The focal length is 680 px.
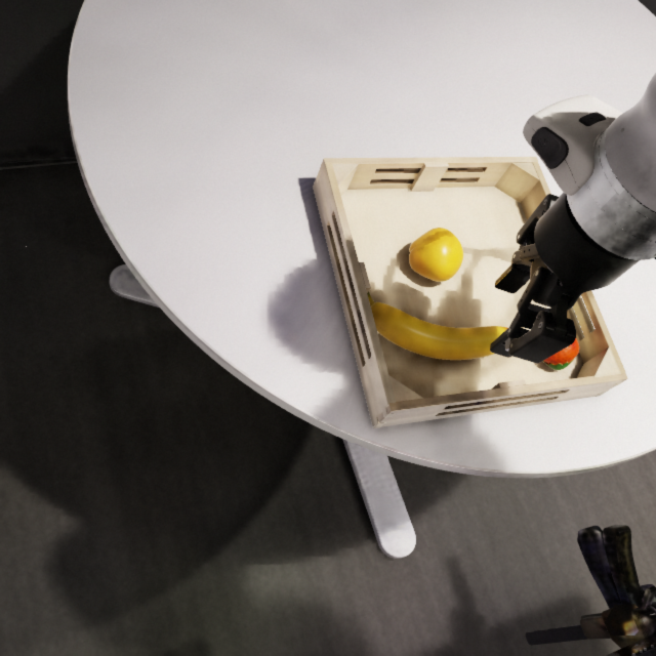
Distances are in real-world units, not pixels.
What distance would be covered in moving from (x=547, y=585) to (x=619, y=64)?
3.396 ft

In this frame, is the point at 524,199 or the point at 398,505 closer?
the point at 524,199

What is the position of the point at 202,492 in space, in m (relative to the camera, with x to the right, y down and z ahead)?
(-0.250, 0.327, 1.358)

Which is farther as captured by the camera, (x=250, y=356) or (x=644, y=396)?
(x=644, y=396)

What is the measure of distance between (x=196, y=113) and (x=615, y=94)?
642 mm

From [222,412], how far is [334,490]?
0.938 feet

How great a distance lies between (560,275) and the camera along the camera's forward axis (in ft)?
1.688

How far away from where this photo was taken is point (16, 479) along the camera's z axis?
1282 mm

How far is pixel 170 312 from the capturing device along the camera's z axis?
27.30 inches

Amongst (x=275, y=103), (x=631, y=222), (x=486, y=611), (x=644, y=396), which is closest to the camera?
(x=631, y=222)

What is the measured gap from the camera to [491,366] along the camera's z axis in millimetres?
754

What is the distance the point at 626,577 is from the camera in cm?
66.0

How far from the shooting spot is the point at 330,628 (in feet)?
4.277

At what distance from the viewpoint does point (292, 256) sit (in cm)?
75.7

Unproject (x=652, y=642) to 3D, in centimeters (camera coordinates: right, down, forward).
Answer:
(28.9, 27.9, 60.8)

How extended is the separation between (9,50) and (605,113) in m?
1.218

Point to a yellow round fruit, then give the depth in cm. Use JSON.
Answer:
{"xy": [441, 248], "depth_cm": 74.0}

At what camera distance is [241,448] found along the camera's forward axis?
4.653ft
